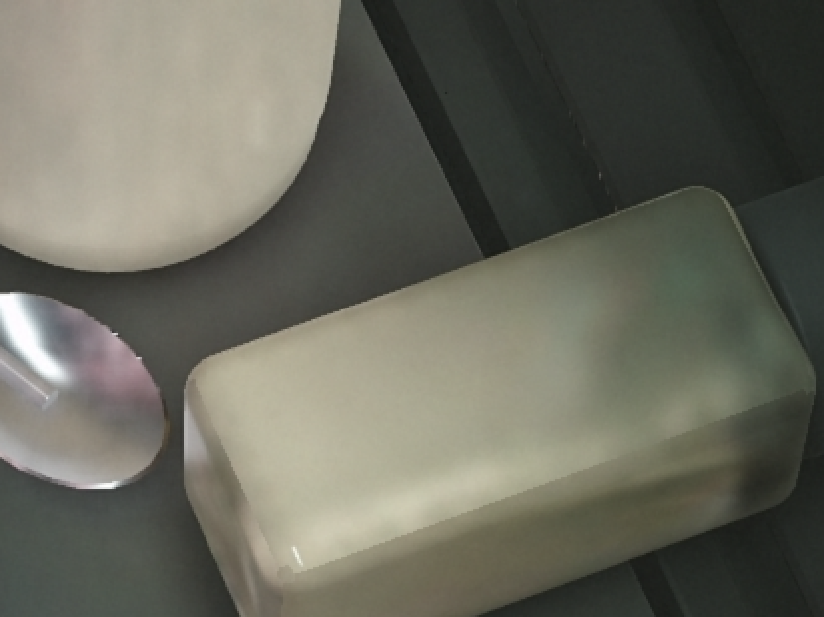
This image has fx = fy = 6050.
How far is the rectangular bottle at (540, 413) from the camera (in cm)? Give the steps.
Physical size ~ 9.3 cm
Endpoints: (205, 536), (789, 322)
Size in the image = sqrt((789 - 205)**2 + (536 - 322)**2) = 622 px
Depth = focal length * physical size / size in the image = 6050 * 9.3 / 622 = 90.5 cm
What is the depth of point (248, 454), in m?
0.890
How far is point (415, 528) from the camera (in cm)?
88.6
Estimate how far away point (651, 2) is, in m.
0.973
